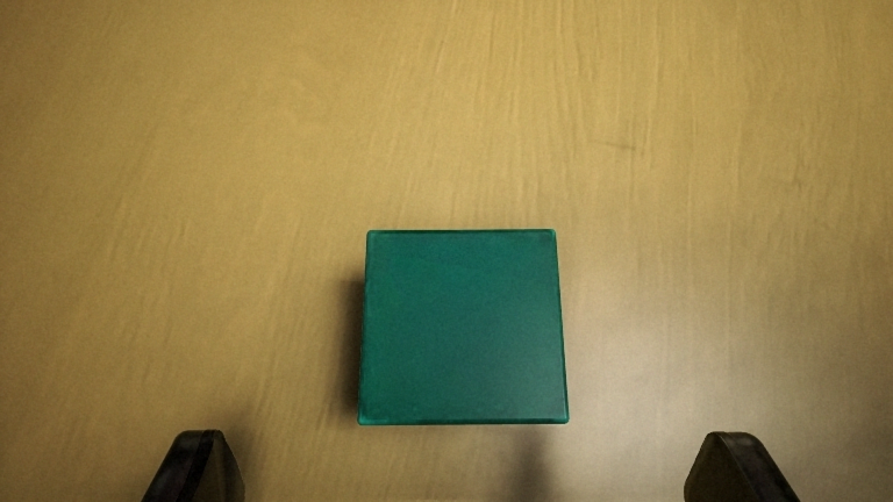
How wide should I open the fingers to get around the green block near (x=445, y=344) (inches)? Digits only.
Answer:
2.0
what depth is the green block near (x=445, y=344) at
(in inches) Digits only.
Answer:
4.6
